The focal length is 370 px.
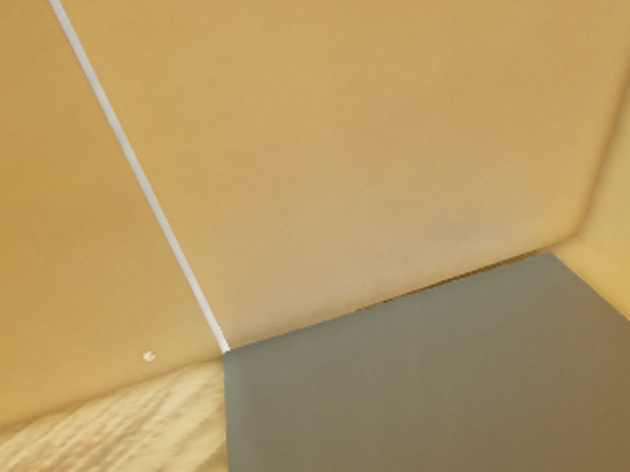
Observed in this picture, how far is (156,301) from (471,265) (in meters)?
0.252

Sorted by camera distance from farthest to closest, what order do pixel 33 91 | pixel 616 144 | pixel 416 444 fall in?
pixel 616 144
pixel 416 444
pixel 33 91

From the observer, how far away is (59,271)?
22.1cm

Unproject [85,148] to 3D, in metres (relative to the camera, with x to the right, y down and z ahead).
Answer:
(-0.115, -0.046, 0.180)

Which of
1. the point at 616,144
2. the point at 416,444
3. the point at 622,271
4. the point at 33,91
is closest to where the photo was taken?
the point at 33,91

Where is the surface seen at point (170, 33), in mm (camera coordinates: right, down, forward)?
(-66, -94, 156)

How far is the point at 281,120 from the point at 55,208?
0.427 ft

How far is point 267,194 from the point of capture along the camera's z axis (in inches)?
8.91

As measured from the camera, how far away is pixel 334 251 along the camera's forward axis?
27.3 centimetres

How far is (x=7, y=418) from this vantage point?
0.940 ft

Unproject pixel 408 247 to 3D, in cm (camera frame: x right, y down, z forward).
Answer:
(7.2, 0.5, 29.2)

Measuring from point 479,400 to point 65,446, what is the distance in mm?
277

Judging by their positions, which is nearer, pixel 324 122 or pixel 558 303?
pixel 324 122

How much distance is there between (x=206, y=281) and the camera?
0.257m

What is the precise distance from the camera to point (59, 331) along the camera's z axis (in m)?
0.249

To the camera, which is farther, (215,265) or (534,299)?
(534,299)

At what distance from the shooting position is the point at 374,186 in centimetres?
24.5

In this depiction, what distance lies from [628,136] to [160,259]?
0.336 m

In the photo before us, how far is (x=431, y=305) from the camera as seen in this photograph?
29.9 centimetres

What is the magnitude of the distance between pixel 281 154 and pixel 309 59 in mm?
56

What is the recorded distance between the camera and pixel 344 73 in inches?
7.49

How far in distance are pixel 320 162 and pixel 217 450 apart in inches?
7.75

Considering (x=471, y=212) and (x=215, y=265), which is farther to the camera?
(x=471, y=212)
